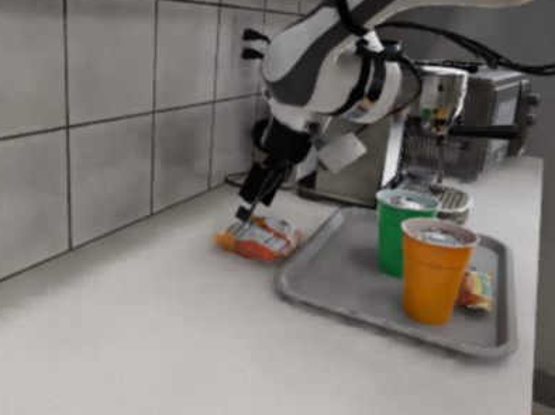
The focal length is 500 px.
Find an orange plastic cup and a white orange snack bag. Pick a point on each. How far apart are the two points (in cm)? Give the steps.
Orange plastic cup: at (437, 280), depth ≈ 62.2 cm
White orange snack bag: at (258, 237), depth ≈ 78.5 cm
Difference across the image ≈ 20.6 cm
Depth difference = 78.5 - 62.2 = 16.3 cm
Distance = √(difference across the image² + depth difference²) = √(20.6² + 16.3²) = 26.3 cm
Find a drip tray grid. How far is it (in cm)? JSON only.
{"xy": [465, 199], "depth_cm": 102.2}
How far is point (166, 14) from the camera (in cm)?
90.3
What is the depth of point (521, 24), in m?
1.592
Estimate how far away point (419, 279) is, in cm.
63.5
